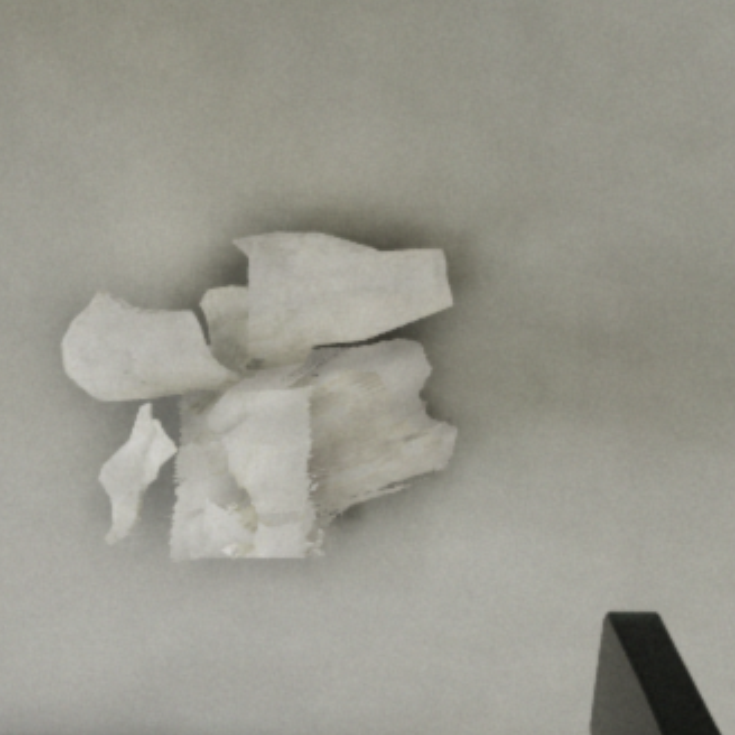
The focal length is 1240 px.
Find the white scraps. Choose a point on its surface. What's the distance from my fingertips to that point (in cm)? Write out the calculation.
Where the fingertips would meet: at (288, 618), depth ≈ 18.3 cm
White scraps: at (283, 467), depth ≈ 21.8 cm
Ahead = object depth - fingertip depth = 21.8 - 18.3 = 3.5 cm
Right of the fingertips ≈ 0.0 cm
Down from the fingertips ≈ -2.1 cm
Total distance = √(ahead² + right² + down²) = √(3.5² + 0.0² + (-2.1)²) = 4.1 cm
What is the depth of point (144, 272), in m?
0.225
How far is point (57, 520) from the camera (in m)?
0.253
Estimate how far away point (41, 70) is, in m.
0.207
